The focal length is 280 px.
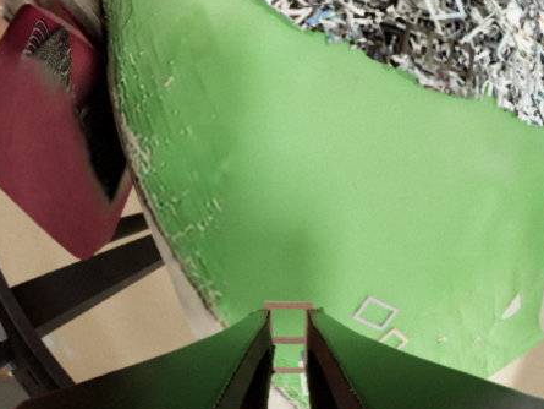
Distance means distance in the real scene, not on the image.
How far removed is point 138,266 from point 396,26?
377 millimetres

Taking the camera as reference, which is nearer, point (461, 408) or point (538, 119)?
point (461, 408)

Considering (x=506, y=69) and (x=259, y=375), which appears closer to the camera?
(x=259, y=375)

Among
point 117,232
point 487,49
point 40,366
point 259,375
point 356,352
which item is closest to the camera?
point 356,352

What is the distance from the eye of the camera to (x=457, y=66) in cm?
9.6

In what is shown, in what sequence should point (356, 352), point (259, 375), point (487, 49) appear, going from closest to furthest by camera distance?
point (356, 352) < point (259, 375) < point (487, 49)

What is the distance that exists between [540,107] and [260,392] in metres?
0.18

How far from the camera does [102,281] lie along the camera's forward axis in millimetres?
276

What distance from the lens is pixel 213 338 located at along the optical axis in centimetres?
5.0

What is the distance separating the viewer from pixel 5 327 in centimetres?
13.5

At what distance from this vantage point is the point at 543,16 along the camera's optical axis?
3.05 inches

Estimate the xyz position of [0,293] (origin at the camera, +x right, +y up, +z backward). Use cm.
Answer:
(-22.0, -7.4, -14.4)

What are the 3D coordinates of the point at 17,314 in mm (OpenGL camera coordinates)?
(-205, -90, -148)

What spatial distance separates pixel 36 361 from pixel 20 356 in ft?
0.05

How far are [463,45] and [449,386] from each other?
0.426 ft

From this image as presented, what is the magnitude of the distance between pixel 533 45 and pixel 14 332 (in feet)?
1.31

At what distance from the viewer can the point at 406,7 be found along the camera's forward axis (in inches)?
3.67

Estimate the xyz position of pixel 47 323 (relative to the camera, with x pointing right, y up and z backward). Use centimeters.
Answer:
(-20.8, -11.2, -18.5)

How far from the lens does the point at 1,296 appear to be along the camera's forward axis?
144mm

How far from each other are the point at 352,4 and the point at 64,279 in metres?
0.33

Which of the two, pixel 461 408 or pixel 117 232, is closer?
pixel 461 408

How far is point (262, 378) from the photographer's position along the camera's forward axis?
67 millimetres

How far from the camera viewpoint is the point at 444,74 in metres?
0.10
